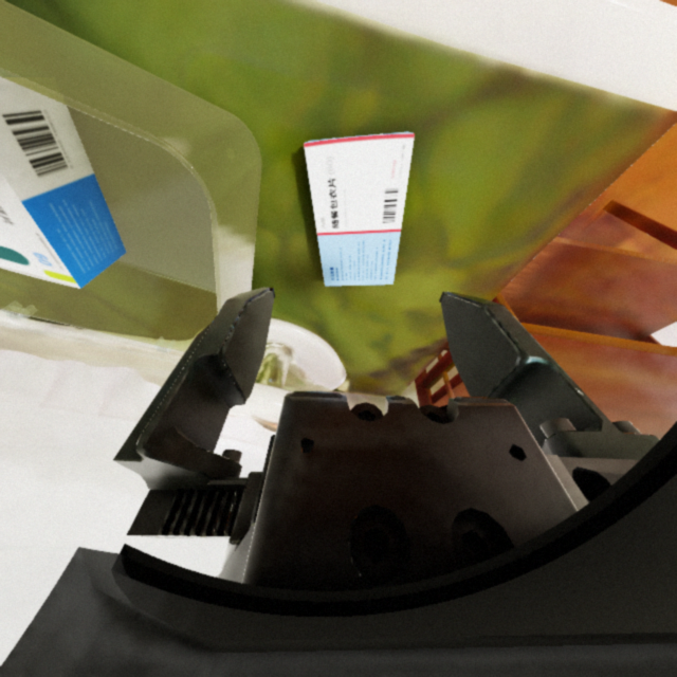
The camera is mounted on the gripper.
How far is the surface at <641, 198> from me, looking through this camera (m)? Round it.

Roughly 0.79 metres.

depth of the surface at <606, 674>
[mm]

Roughly 11 millimetres.

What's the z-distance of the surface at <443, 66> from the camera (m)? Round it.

Roughly 0.12 metres.

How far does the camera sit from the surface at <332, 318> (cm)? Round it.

Roughly 29 centimetres.

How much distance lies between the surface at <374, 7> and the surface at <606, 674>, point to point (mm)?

Roughly 214 millimetres.

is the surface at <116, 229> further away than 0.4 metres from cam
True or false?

False.

